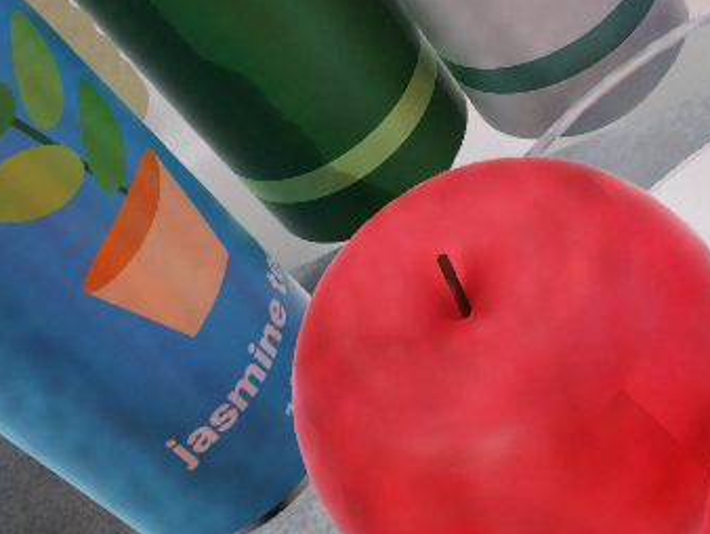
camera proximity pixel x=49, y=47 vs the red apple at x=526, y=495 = The red apple at x=526, y=495.
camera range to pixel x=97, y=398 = 26 centimetres.
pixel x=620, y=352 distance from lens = 19 centimetres.
